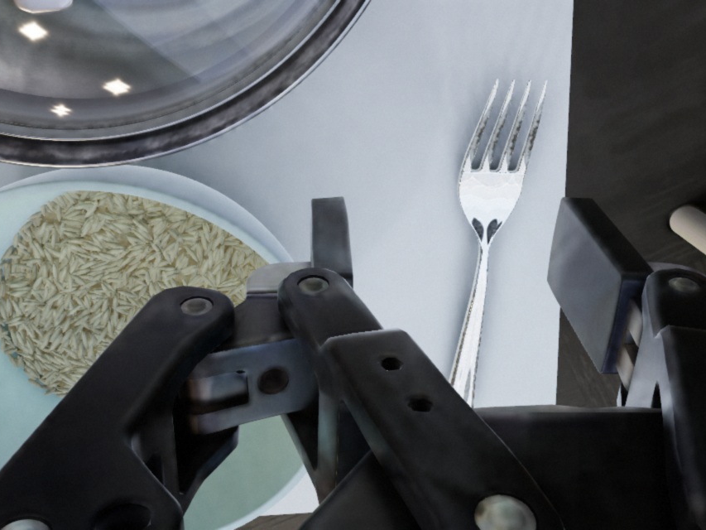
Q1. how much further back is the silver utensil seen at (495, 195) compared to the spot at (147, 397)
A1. About 210mm.

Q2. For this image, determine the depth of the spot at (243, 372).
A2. About 123mm.

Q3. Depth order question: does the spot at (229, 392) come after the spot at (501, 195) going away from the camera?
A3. Nope.

